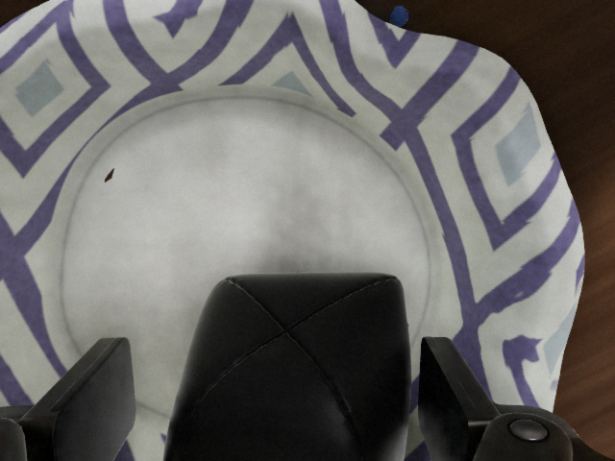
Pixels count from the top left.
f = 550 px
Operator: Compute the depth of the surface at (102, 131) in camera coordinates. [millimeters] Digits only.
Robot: 138
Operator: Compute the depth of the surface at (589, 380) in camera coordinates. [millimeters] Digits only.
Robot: 154
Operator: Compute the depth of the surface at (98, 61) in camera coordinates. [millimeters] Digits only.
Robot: 113
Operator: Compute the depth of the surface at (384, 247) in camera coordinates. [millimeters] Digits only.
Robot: 145
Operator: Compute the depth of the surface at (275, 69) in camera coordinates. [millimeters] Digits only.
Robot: 128
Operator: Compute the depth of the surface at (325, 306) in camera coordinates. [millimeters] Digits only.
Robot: 118
